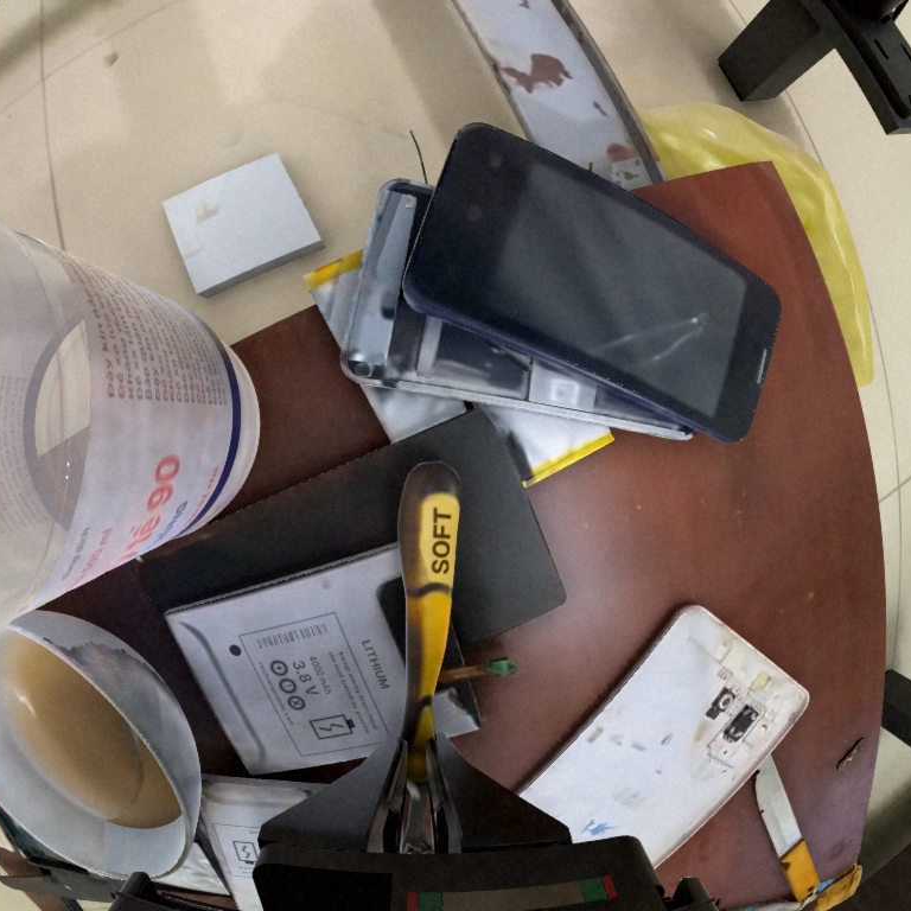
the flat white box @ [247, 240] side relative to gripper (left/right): left
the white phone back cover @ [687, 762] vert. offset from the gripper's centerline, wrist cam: down: 4 centimetres
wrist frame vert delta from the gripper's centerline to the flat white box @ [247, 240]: up: 21 centimetres
